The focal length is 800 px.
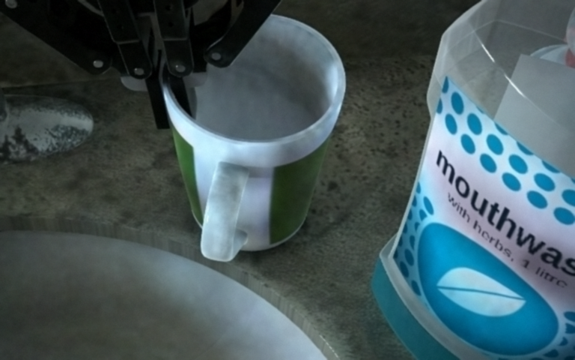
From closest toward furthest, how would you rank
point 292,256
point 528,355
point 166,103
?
1. point 528,355
2. point 166,103
3. point 292,256

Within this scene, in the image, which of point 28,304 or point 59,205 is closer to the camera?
point 59,205

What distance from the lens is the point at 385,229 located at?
48.4 cm

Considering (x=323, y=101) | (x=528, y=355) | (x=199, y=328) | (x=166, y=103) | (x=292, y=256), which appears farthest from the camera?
(x=199, y=328)

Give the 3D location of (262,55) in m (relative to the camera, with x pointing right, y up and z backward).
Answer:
(-0.014, 0.069, -0.443)

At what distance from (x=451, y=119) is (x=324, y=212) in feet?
0.617

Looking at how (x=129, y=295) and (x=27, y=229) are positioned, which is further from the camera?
(x=129, y=295)

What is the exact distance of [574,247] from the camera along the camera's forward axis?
29.5 centimetres

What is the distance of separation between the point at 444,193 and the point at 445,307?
67 millimetres

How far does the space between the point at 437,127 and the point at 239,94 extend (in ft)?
0.549

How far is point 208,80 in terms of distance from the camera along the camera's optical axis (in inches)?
17.44

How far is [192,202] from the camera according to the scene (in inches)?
17.73

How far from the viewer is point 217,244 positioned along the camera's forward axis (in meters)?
0.371

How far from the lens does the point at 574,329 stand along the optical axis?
0.333 meters

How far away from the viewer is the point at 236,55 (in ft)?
1.222

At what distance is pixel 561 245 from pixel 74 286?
34.0 centimetres

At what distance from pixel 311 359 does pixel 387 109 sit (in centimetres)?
18.2

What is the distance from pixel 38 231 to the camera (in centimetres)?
48.4

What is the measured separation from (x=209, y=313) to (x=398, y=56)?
0.744 feet

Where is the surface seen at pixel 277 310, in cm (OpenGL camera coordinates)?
(-0.6, -7.6, -46.6)

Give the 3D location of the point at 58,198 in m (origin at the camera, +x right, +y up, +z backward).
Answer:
(-0.137, -0.011, -0.480)

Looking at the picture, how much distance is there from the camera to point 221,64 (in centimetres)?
37.7

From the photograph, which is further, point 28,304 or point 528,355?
point 28,304
